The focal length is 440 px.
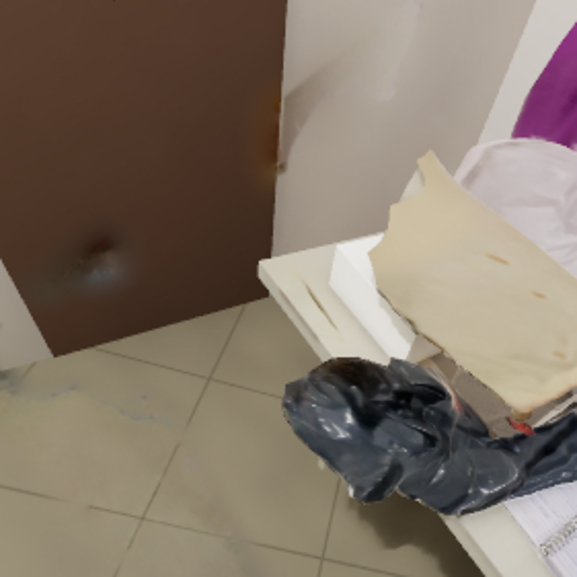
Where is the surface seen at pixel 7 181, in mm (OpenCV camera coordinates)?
(-520, -161, 1089)

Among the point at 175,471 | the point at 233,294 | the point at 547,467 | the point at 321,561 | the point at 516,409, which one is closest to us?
the point at 516,409

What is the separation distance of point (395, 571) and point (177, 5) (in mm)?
1287

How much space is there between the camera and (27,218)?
1.15 meters

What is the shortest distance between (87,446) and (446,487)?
1.08 metres

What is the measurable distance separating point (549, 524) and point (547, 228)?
34.2 cm

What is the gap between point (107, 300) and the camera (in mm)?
1356

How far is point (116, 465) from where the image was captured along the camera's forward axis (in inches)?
44.96

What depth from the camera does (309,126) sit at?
1351 millimetres

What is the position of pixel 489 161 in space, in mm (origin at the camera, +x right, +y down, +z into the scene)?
(265, -147, 584)

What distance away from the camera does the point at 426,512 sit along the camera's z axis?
1.06m

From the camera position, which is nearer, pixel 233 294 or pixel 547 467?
pixel 547 467

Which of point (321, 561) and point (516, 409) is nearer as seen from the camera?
point (516, 409)

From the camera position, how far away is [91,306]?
1.34 metres

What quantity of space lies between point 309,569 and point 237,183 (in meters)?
1.02

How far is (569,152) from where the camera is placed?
544mm

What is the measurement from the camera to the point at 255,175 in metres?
1.35
